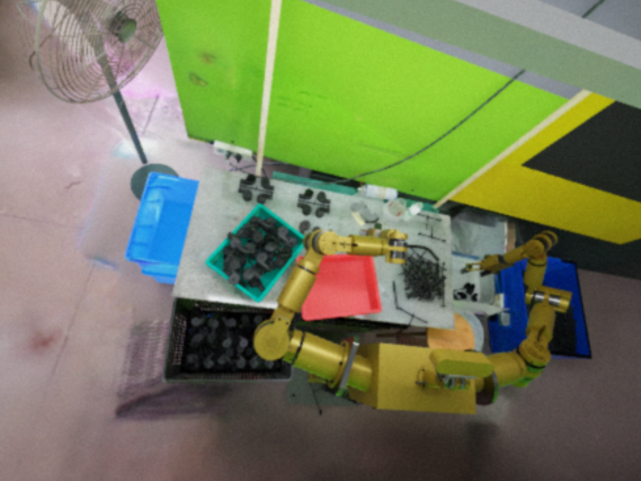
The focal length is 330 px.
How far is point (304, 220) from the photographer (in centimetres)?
149.5

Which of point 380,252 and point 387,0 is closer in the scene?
point 387,0

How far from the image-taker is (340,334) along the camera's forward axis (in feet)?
6.978

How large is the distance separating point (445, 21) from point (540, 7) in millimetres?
114

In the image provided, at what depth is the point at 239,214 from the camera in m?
1.461

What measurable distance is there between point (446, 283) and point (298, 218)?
2.601 ft

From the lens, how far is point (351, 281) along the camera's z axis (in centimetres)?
147.6

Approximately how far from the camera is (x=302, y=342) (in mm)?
928

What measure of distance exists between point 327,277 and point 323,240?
0.483 m

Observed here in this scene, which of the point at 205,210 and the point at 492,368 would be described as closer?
the point at 492,368

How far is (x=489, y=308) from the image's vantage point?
2057 mm

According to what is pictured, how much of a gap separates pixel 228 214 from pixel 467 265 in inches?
42.51

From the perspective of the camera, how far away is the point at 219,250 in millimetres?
1311

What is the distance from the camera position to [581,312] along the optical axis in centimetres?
226.6

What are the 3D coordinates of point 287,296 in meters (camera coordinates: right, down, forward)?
(-0.101, 0.174, 0.998)

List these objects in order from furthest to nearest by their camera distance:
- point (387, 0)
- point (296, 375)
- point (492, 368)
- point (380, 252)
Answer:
1. point (296, 375)
2. point (380, 252)
3. point (492, 368)
4. point (387, 0)

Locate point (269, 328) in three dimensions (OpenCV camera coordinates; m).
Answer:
(-0.138, 0.237, 0.873)
